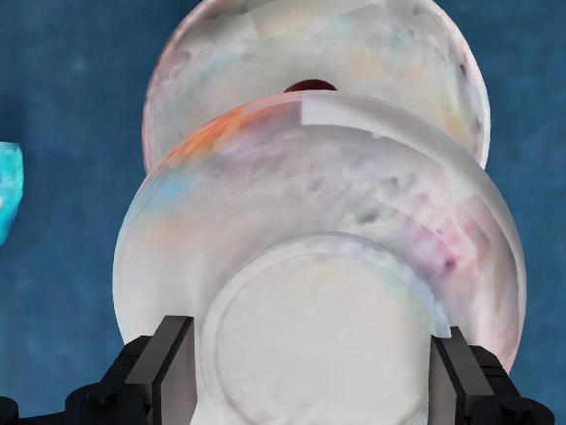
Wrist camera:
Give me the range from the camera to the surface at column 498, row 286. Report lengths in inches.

Approx. 6.1 inches.

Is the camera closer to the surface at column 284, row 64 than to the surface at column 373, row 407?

No.

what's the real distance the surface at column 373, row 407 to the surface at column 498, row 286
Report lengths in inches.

Approx. 1.5 inches.

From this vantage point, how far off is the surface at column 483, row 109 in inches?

Approx. 9.0 inches.

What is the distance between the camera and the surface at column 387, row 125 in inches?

Approx. 6.5 inches.

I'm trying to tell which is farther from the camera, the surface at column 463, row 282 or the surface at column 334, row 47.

The surface at column 334, row 47.

